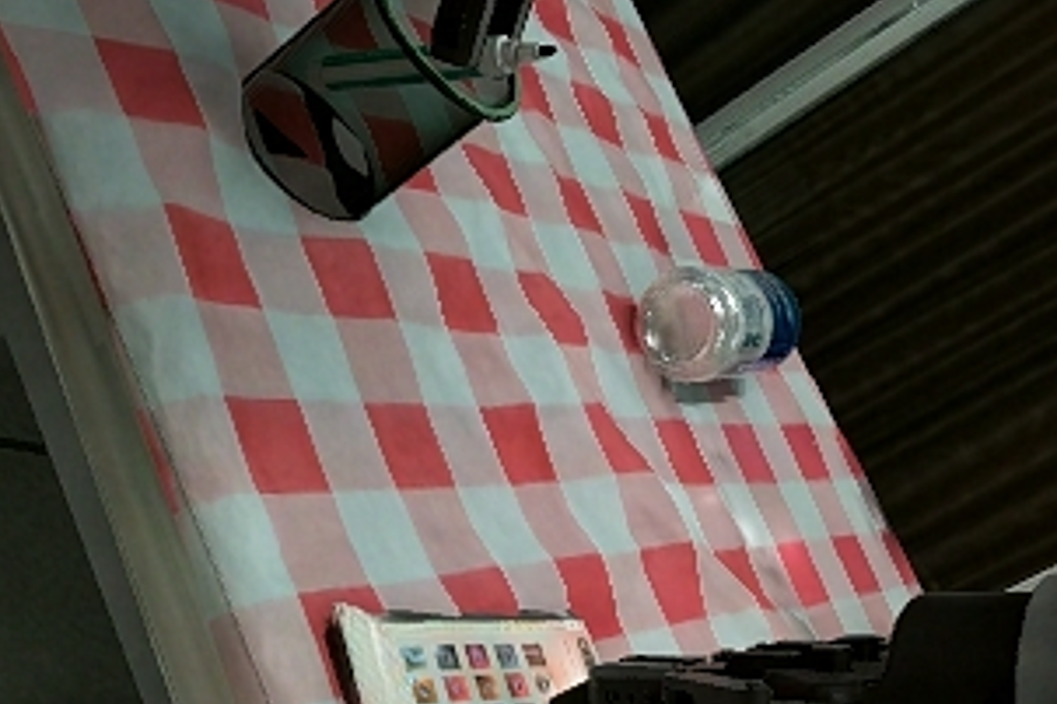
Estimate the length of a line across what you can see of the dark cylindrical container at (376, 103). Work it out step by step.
Real span: about 7.7 cm
Edges: (318, 14), (424, 167)
Apparent span = sqrt((424 - 318)^2 + (167 - 14)^2) = 186 px
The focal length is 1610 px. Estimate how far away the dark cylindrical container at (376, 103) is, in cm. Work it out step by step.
Depth = focal length * real span / apparent span = 1610 * 7.7 / 186 = 66.7 cm
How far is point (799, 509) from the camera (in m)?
1.00
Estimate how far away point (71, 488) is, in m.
0.62
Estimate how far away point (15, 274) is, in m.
0.64
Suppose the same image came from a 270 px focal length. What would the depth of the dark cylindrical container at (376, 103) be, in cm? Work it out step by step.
Depth = focal length * real span / apparent span = 270 * 7.7 / 186 = 11.2 cm
